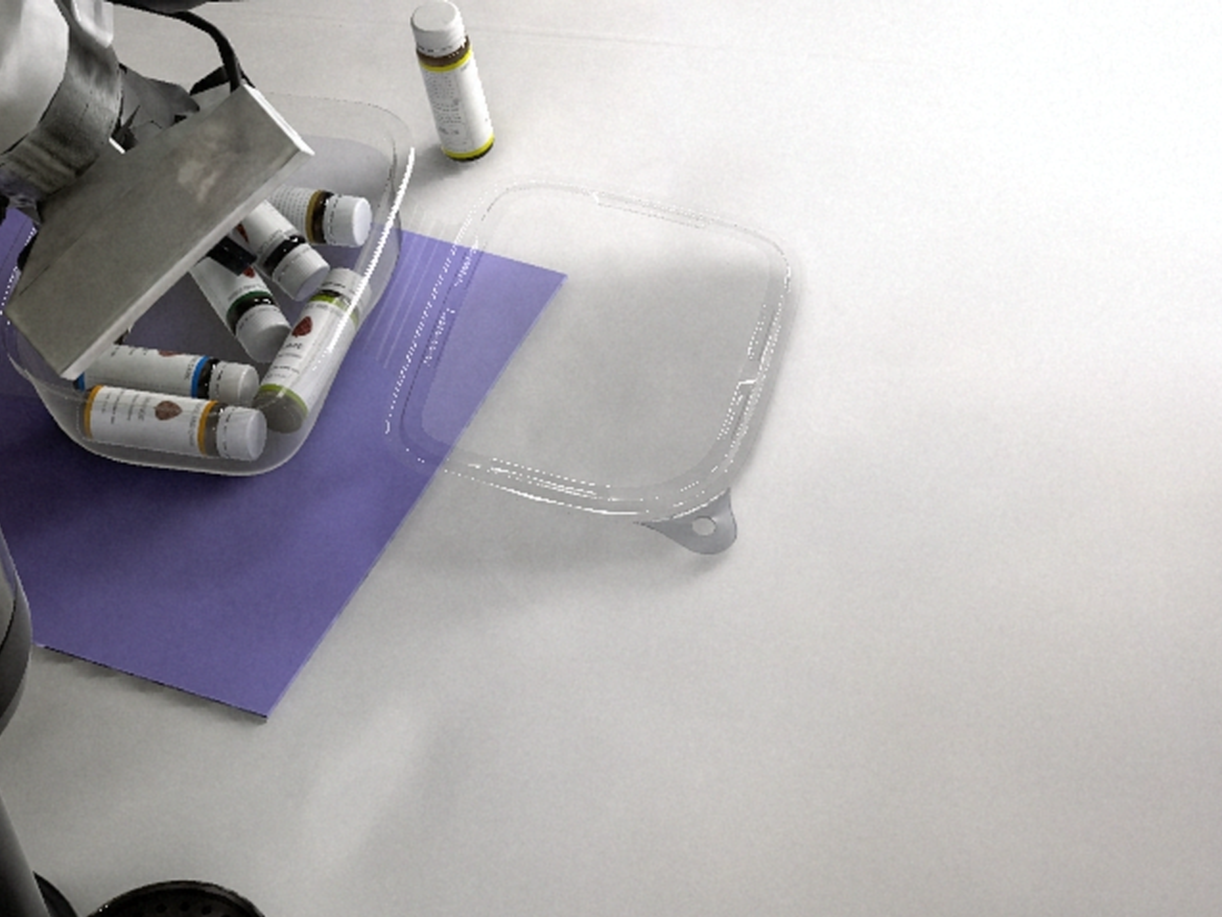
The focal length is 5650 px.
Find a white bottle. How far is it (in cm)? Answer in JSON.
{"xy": [470, 131], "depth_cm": 245.1}
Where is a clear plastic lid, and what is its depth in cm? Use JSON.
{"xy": [593, 369], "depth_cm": 233.3}
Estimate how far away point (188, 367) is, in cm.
236.9
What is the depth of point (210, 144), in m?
2.203
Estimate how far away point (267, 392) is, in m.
2.351
